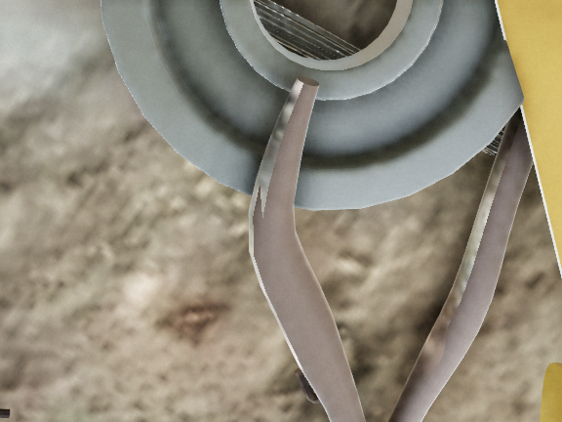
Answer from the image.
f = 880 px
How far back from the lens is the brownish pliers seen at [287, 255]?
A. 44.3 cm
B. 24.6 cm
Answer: B
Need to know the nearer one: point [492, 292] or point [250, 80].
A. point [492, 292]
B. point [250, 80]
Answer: B
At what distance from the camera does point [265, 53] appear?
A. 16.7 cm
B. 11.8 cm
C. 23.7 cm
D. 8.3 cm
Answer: C
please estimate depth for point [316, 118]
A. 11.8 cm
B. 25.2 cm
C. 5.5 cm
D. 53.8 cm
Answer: B
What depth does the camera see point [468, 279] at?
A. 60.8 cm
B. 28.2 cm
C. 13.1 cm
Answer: B
